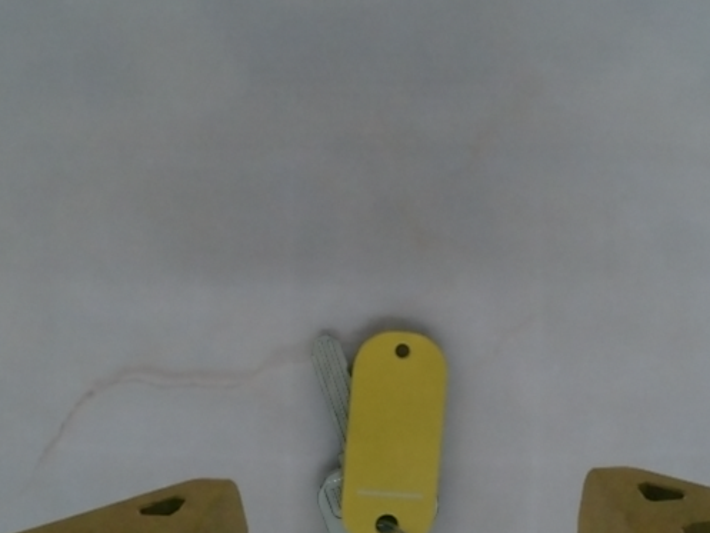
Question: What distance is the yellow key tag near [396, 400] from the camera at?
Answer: Approximately 16cm

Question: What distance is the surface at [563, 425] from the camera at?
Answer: Approximately 16cm

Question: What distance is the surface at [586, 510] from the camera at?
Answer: Approximately 9cm

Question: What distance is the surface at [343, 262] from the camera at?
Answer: Approximately 17cm

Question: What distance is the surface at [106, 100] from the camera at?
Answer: Approximately 18cm

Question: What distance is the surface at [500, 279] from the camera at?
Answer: Approximately 17cm

